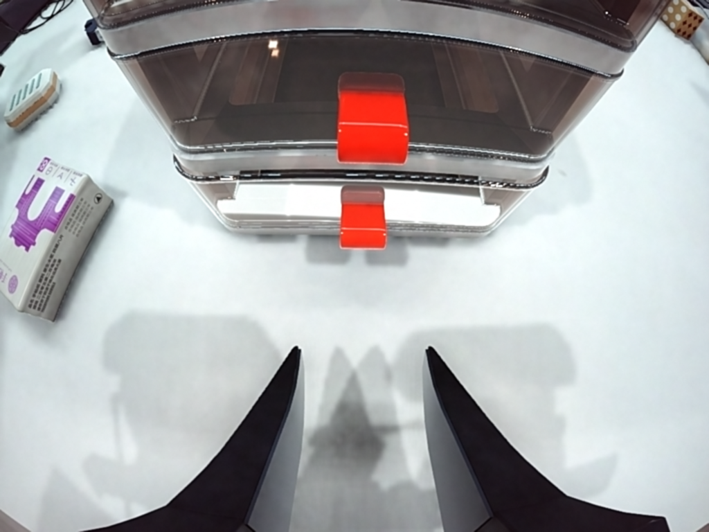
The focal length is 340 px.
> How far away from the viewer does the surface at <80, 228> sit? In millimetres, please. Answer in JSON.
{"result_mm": 135}
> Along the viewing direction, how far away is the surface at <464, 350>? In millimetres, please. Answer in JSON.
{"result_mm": 135}
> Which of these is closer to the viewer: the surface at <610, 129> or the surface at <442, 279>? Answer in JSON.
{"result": "surface at <442, 279>"}
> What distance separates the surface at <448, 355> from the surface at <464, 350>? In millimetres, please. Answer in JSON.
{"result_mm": 8}
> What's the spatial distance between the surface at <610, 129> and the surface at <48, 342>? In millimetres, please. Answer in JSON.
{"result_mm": 372}
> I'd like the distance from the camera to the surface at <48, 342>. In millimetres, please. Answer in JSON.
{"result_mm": 128}
